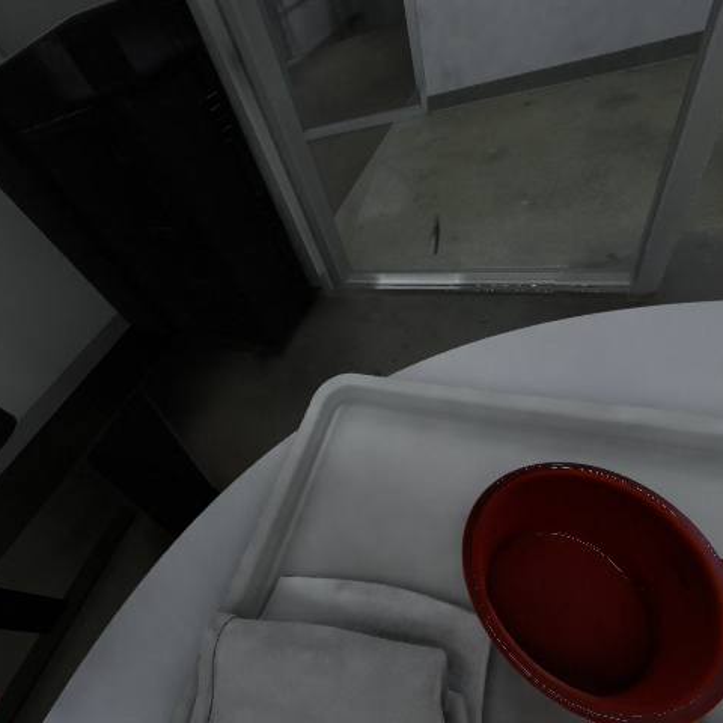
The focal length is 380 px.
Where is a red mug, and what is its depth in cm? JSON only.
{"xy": [598, 622], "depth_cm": 19.8}
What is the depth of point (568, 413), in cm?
25.0
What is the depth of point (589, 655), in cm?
19.1
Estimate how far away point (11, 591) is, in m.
0.943
